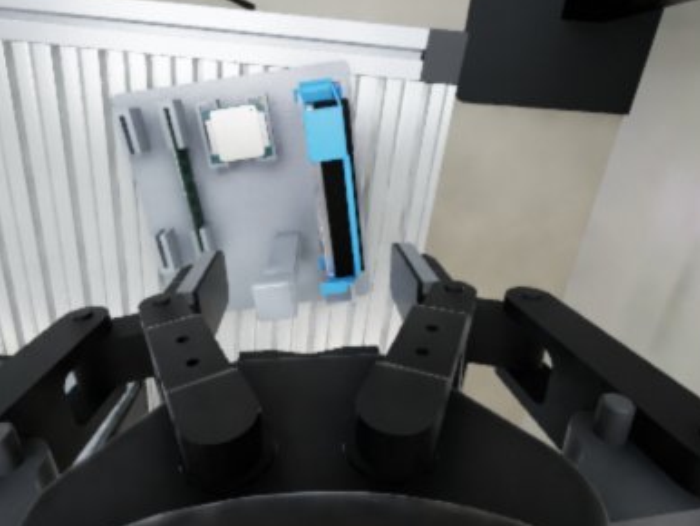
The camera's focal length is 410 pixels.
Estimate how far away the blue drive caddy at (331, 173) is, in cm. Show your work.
Physical span: about 11.7 cm
Edge pixels: (318, 80), (348, 284)
Span in the image = sqrt((348 - 318)^2 + (284 - 80)^2) = 206 px
Depth = focal length * physical span / span in the image = 410 * 11.7 / 206 = 23.3 cm
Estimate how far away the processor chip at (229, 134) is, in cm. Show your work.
Physical span: about 5.2 cm
Edge pixels: (208, 138), (267, 128)
Span in the image = sqrt((267 - 208)^2 + (138 - 128)^2) = 60 px
Depth = focal length * physical span / span in the image = 410 * 5.2 / 60 = 35.5 cm
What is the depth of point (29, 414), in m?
0.079
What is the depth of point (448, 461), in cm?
6.1
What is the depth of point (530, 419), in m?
1.490
